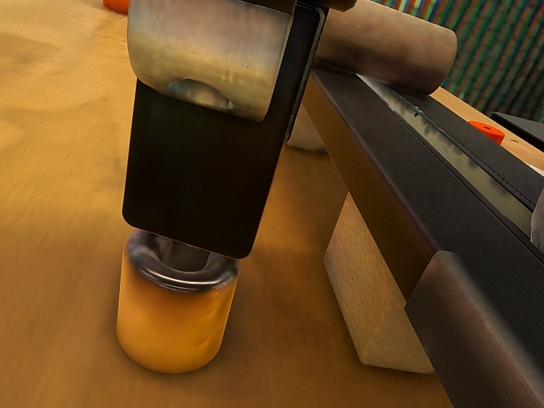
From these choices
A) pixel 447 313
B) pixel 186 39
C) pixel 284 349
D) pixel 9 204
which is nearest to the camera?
pixel 186 39

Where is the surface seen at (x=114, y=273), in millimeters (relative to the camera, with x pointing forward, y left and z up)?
(128, 46, -20)

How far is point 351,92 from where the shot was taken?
6.63 inches

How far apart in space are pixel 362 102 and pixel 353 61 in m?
0.044

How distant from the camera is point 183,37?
43mm

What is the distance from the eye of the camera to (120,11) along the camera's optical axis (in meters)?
0.481

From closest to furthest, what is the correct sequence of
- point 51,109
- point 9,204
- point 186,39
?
point 186,39, point 9,204, point 51,109

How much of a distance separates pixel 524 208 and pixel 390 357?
5.2cm

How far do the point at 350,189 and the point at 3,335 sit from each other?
3.67 inches

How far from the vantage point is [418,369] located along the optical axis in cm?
12.6

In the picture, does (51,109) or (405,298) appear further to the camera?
(51,109)

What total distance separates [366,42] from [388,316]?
12.2 cm

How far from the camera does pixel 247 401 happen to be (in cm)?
10.4

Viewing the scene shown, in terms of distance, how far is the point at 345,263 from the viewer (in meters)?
0.143

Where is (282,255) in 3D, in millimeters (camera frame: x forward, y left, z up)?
(162, -4, -19)

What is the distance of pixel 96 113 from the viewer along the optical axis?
22.7 cm

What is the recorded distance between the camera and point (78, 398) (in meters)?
0.092

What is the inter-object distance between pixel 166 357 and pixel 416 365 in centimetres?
7.1

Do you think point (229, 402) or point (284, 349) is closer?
point (229, 402)

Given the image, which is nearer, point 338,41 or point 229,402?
point 229,402

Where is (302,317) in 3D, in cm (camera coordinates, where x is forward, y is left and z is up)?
(13.6, -0.9, -3.5)

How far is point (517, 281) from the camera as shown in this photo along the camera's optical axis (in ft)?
0.244

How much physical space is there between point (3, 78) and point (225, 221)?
225mm
